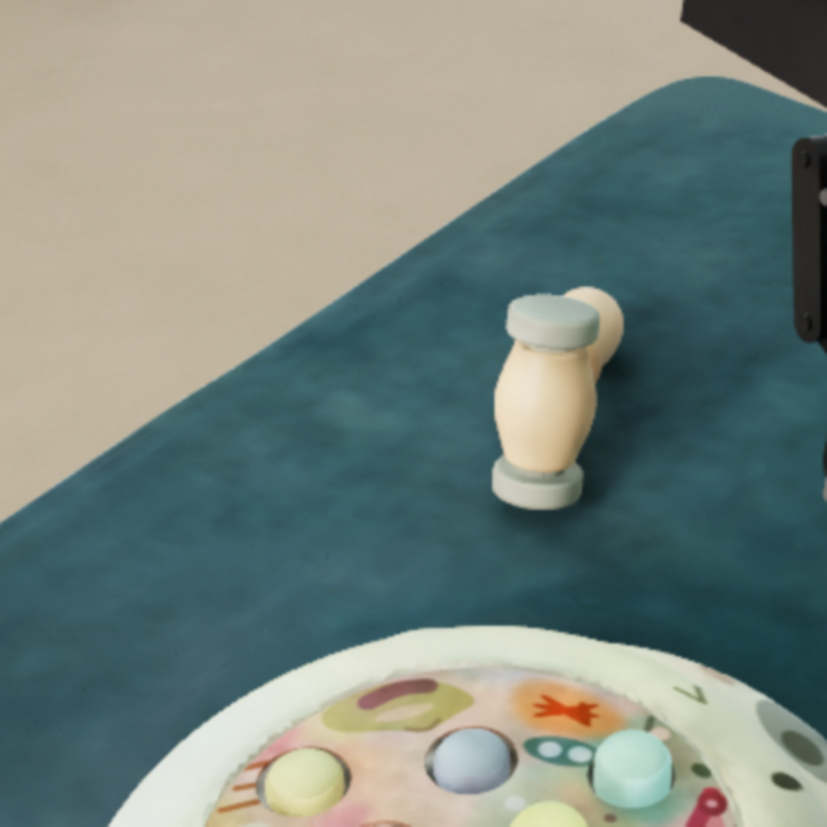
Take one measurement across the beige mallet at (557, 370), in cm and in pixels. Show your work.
Real span ~ 8.0 cm
Endpoints: (535, 509), (570, 291)
Apparent span = sqrt((570 - 535)**2 + (509 - 291)**2) = 221 px
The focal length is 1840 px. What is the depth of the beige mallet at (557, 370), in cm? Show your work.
Depth = focal length * real span / apparent span = 1840 * 8.0 / 221 = 66.6 cm
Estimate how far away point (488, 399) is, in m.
0.740
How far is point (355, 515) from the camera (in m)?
0.674
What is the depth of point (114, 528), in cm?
66.3
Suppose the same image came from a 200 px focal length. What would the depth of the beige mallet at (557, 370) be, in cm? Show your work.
Depth = focal length * real span / apparent span = 200 * 8.0 / 221 = 7.2 cm
